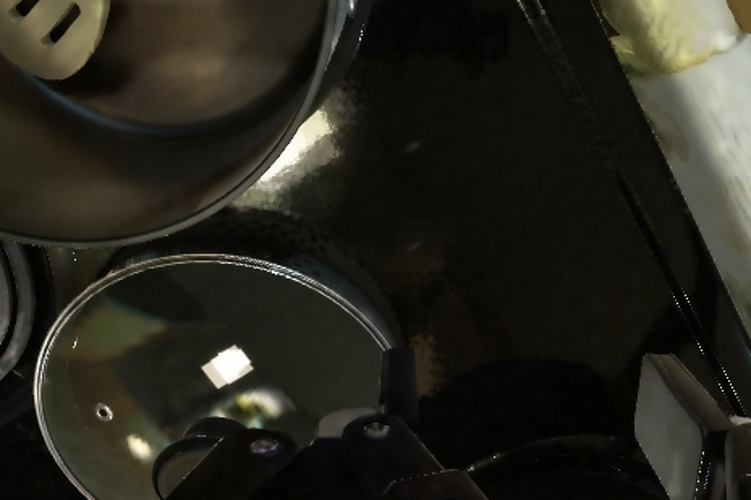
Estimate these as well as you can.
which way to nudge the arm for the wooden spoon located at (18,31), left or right Left.
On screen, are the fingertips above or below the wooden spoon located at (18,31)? Below.
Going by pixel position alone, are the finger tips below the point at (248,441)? Nope.
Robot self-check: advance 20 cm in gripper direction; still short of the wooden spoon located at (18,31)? Nope.
